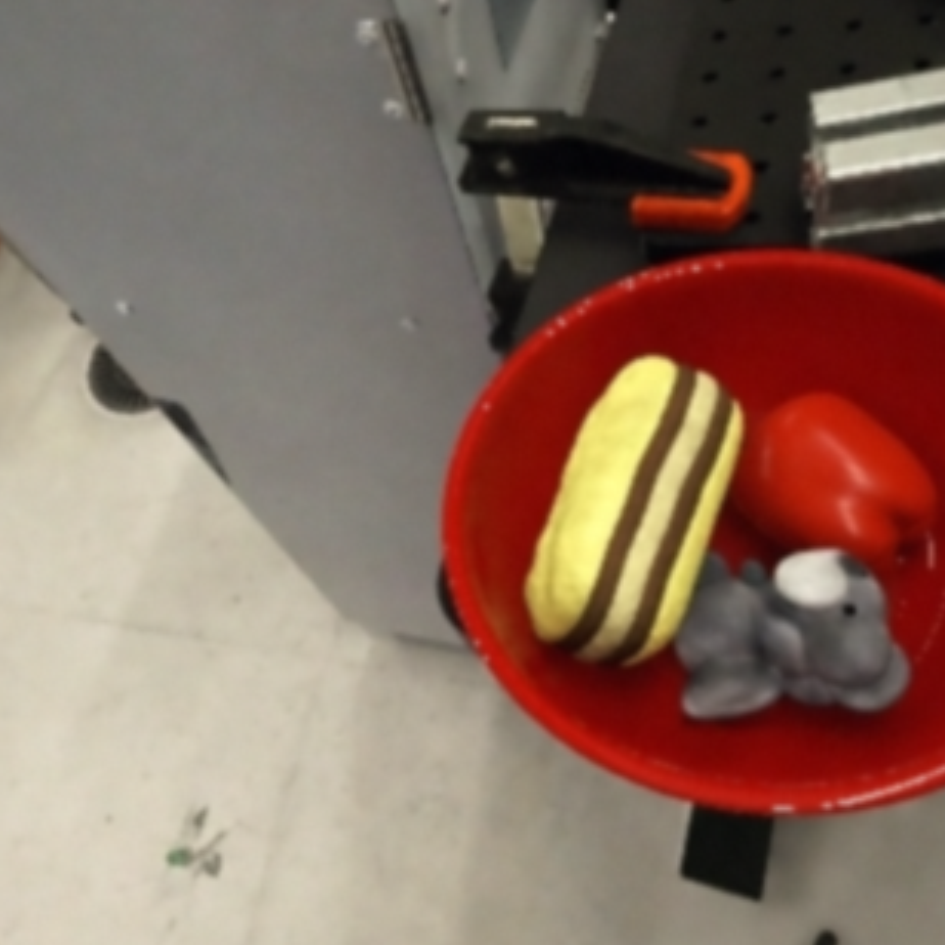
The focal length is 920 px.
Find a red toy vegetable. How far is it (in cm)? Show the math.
Pixel: (808, 480)
Edge pixels: (757, 426), (902, 542)
Apparent size = √((902 - 757)² + (542 - 426)²) = 186 px
Physical size ≈ 4.8 cm
Depth = focal length × physical size / apparent size = 920 × 4.8 / 186 = 23.7 cm
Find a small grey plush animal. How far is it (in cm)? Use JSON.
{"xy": [750, 645], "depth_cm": 23.8}
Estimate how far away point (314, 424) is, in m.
0.640
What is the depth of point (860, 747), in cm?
22.6
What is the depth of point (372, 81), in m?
0.364
